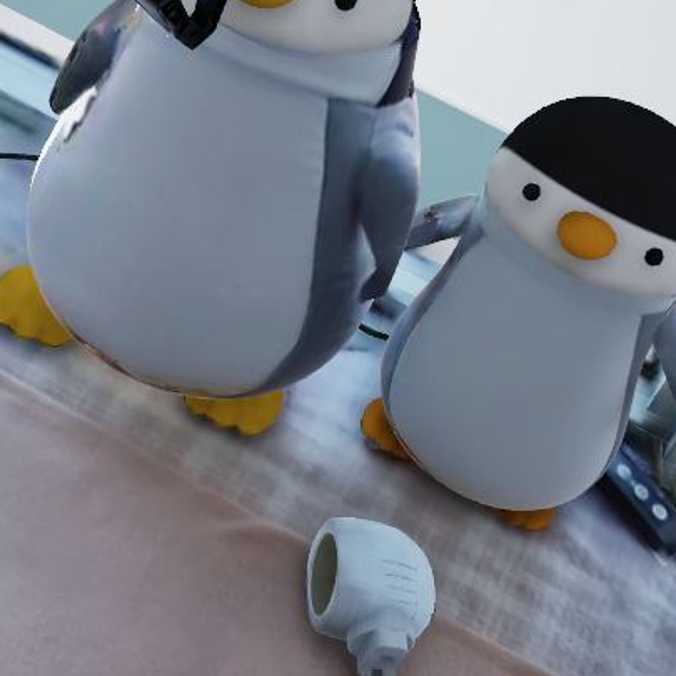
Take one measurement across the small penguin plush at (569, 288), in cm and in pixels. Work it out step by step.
Actual size ≈ 23.9 cm
Edges: (510, 523), (618, 98)
Size in pixels = √((618 − 510)² + (523 − 98)²) = 439 px
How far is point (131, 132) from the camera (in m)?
0.809
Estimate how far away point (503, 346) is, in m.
0.818
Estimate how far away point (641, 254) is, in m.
0.785
